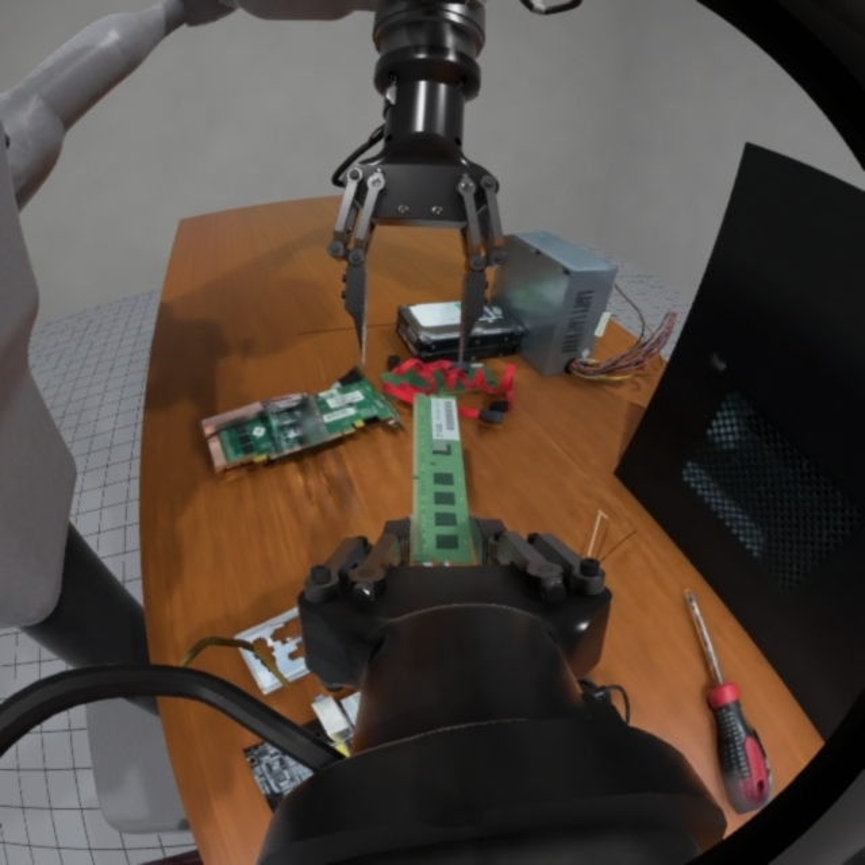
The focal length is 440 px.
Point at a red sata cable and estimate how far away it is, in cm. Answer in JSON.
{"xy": [450, 383], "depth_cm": 49.1}
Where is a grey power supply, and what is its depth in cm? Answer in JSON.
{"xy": [546, 300], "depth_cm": 51.4}
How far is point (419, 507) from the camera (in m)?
0.23
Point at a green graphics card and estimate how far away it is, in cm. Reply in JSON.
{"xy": [243, 448], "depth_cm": 38.7}
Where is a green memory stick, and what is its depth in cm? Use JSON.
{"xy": [439, 439], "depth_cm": 27.1}
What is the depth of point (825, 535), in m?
0.22
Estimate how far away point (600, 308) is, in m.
0.52
